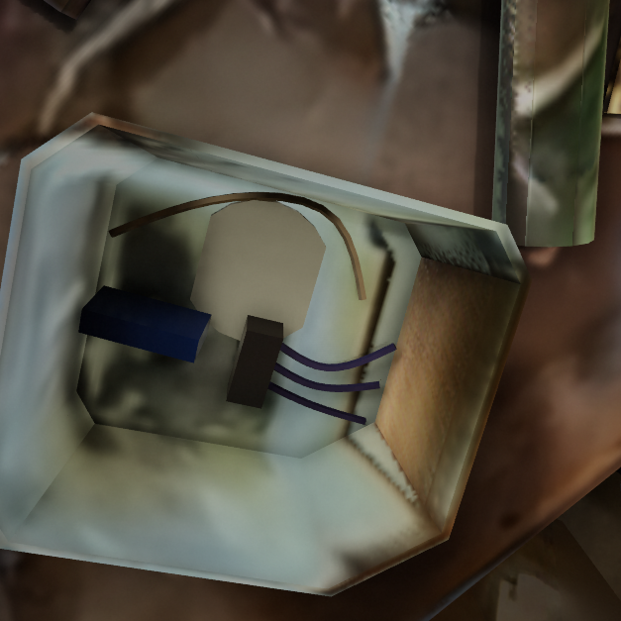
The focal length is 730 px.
A string stretched from the small wired switch at x=242, y=384 to the flat rounded disc at x=272, y=264 would measure 0.8in.
In camera coordinates, the spot at pixel x=16, y=488 has a depth of 4.1in.
The camera's distance to the small blue block at x=148, y=320 comes out to 4.4in.
The flat rounded disc at x=272, y=264 has a depth from the camera of 4.7in.
In camera coordinates, the small wired switch at x=242, y=384 has a depth of 4.7in.
As the crow flies, the small blue block at x=148, y=320 to the spot at pixel x=314, y=69 is 1.9in.
The spot at pixel x=9, y=185 has a depth from the camera of 4.6in.
From the viewpoint of this photo, the spot at pixel x=459, y=452 is 4.0in away.
